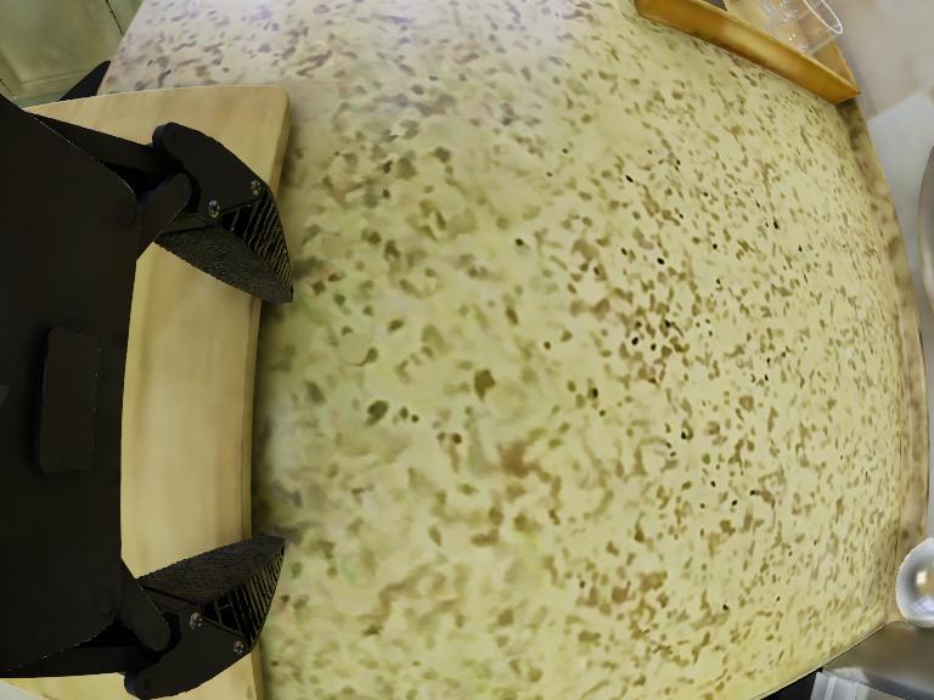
the surface at (581, 444) vs the wooden tray located at (754, 41) nearest fingers: The surface at (581, 444)
hand-frame displacement to the surface at (483, 363): Right 7.9 centimetres / up 2.6 centimetres / forward 1.7 centimetres
Cam view up-or-down from the gripper axis for the surface at (588, 83): Up
forward distance from the jaw tips along the tool axis to the surface at (588, 83): 3.8 centimetres
the surface at (588, 83) horizontal side vs hand: Right
